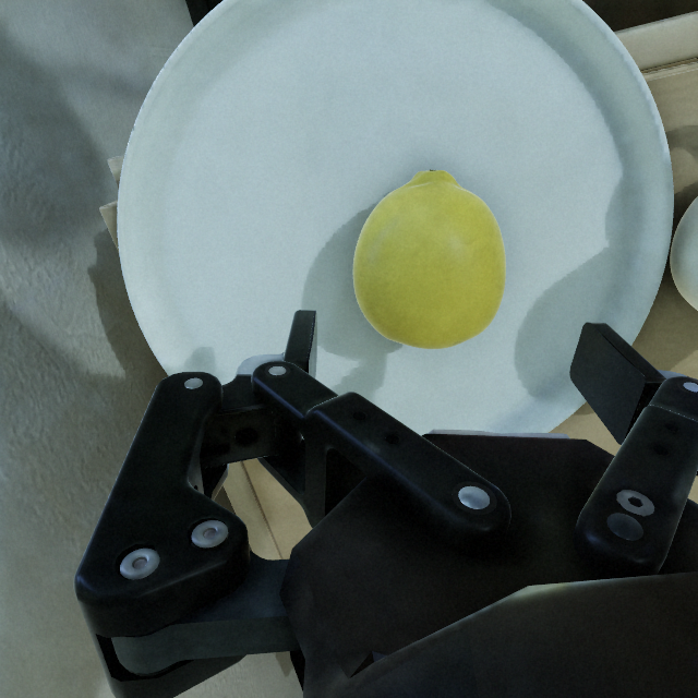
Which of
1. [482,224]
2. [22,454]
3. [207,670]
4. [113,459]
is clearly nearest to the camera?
[207,670]

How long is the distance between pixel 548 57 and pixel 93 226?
0.36 meters

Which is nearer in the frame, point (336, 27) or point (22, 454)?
point (336, 27)

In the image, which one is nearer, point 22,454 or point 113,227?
point 113,227

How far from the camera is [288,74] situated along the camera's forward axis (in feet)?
0.70

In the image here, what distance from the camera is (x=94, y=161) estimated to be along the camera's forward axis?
1.377 feet

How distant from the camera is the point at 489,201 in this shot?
0.770ft

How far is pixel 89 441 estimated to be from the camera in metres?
0.35

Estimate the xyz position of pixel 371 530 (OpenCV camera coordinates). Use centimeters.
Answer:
(0.4, 2.9, 7.8)

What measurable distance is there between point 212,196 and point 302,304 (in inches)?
2.76

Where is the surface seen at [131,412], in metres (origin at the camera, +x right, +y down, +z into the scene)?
(-0.183, 0.054, 0.409)

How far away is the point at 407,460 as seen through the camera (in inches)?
3.28

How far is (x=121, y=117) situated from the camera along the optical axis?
0.48m

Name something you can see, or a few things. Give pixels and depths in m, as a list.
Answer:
- lemon (436, 241): 0.188 m

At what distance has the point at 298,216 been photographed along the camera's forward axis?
240 millimetres

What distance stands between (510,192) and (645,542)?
0.20m

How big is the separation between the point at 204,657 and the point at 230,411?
0.163 ft

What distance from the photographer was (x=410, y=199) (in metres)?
0.20
